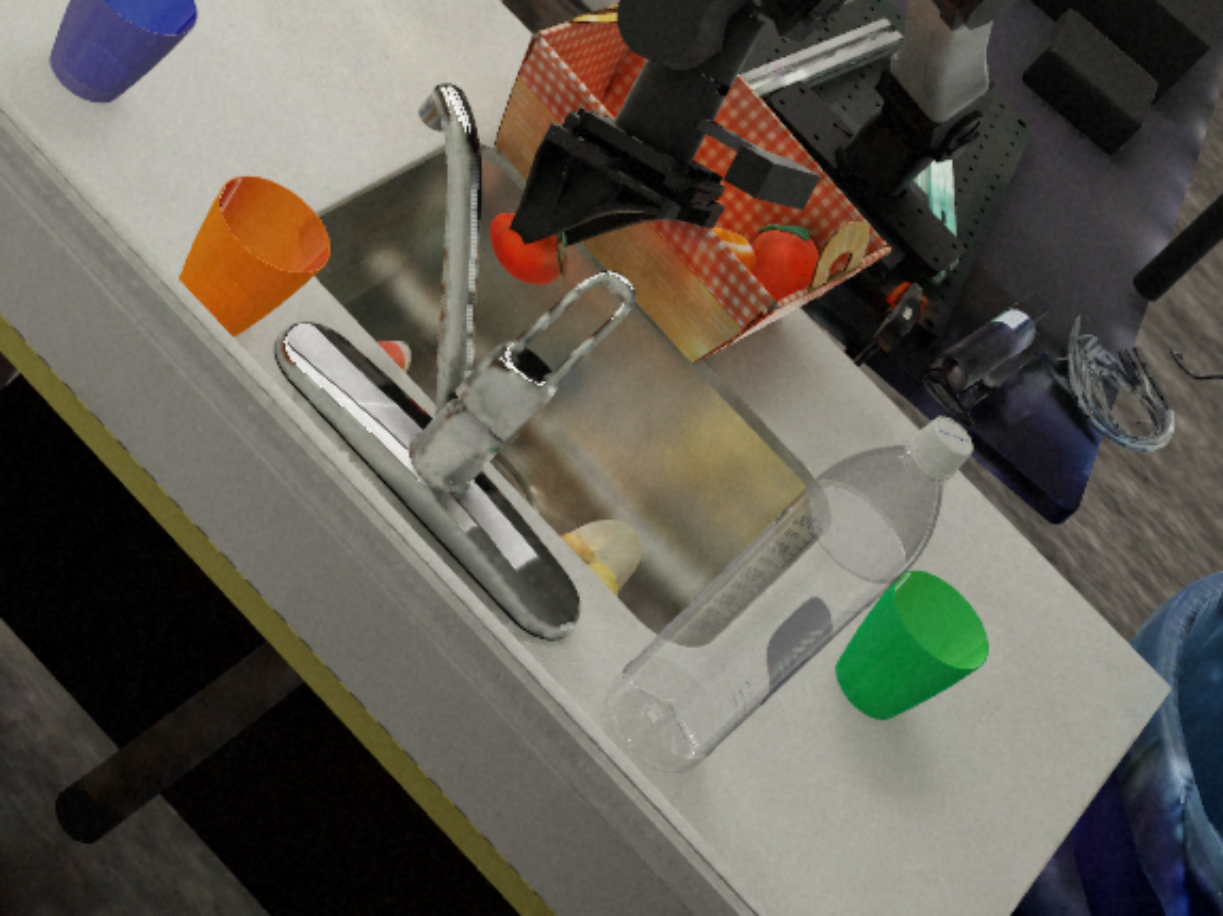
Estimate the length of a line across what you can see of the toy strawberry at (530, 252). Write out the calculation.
Actual size ≈ 5.3 cm
Edge pixels: (490, 236), (566, 266)
Size in the image = √((566 - 490)² + (266 - 236)²) = 82 px
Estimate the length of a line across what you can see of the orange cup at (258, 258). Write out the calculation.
Actual size ≈ 7.1 cm
Edge pixels: (209, 209), (293, 293)
Size in the image = √((293 - 209)² + (293 - 209)²) = 119 px
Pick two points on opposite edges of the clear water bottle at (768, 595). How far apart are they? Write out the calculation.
Actual size ≈ 7.1 cm
Edge pixels: (734, 560), (822, 649)
Size in the image = √((822 - 734)² + (649 - 560)²) = 125 px
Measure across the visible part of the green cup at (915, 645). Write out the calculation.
Actual size ≈ 10.1 cm
Edge pixels: (855, 707), (964, 597)
Size in the image = √((964 - 855)² + (707 - 597)²) = 155 px
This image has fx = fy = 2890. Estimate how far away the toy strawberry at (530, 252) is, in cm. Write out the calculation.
Depth = focal length × actual size / size in the image = 2890 × 5.3 / 82 = 186.8 cm
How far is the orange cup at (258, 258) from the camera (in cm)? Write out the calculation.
Depth = focal length × actual size / size in the image = 2890 × 7.1 / 119 = 172.4 cm
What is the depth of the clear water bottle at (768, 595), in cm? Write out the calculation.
Depth = focal length × actual size / size in the image = 2890 × 7.1 / 125 = 164.2 cm
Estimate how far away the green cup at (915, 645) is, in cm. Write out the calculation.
Depth = focal length × actual size / size in the image = 2890 × 10.1 / 155 = 188.3 cm
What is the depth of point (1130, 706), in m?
2.061
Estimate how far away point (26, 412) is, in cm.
216.3
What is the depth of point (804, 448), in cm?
204.1
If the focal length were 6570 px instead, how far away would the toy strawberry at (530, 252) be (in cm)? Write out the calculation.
Depth = focal length × actual size / size in the image = 6570 × 5.3 / 82 = 424.6 cm
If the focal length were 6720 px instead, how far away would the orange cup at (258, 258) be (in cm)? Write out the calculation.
Depth = focal length × actual size / size in the image = 6720 × 7.1 / 119 = 400.9 cm
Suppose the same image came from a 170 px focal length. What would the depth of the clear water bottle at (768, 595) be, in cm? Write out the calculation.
Depth = focal length × actual size / size in the image = 170 × 7.1 / 125 = 9.7 cm
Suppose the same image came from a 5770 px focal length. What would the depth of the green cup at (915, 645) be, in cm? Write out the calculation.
Depth = focal length × actual size / size in the image = 5770 × 10.1 / 155 = 376.0 cm
